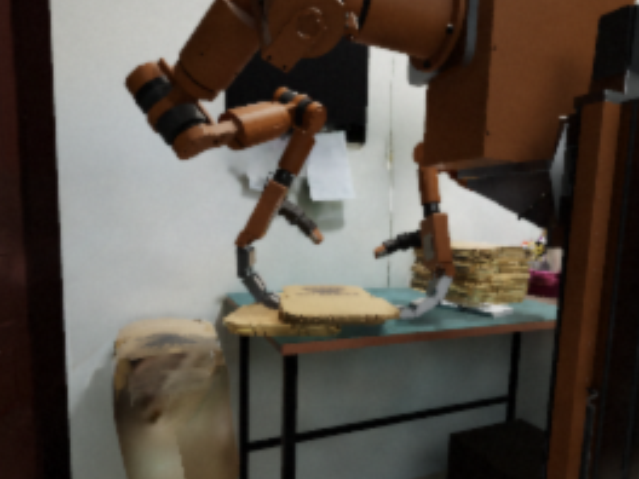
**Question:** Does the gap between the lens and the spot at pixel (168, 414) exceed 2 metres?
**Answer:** no

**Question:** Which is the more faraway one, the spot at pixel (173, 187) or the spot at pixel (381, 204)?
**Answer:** the spot at pixel (381, 204)

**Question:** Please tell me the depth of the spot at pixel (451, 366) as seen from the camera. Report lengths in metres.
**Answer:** 1.75 metres

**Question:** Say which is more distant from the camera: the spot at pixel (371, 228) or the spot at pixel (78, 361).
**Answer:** the spot at pixel (371, 228)

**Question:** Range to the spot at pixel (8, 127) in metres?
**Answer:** 1.22 metres

